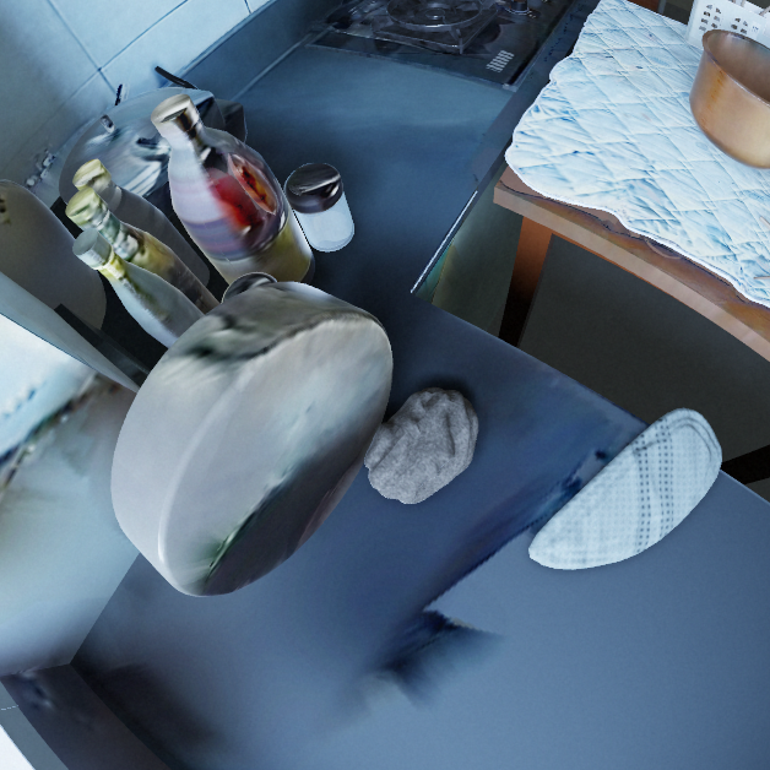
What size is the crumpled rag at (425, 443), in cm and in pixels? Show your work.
Actual span ≈ 13.2 cm
Endpoints: (377, 490), (469, 402)
Span in pixels = √((469 - 377)² + (490 - 402)²) = 127 px
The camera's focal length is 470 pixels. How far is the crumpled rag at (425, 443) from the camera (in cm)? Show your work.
Depth = focal length × actual span / span in pixels = 470 × 13.2 / 127 = 48.9 cm
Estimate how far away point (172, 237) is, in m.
0.546
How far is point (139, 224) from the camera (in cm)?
49.5
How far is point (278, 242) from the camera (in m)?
0.500
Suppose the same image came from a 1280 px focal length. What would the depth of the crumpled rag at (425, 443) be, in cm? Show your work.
Depth = focal length × actual span / span in pixels = 1280 × 13.2 / 127 = 133.0 cm
